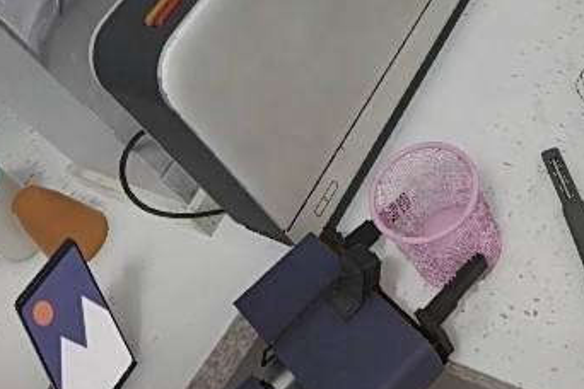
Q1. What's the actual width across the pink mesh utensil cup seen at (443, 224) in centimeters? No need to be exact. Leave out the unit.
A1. 8

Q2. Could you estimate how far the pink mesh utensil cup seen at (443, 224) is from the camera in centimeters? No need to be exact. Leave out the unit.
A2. 66

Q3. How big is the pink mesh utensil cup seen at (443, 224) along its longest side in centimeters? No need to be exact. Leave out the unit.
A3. 12

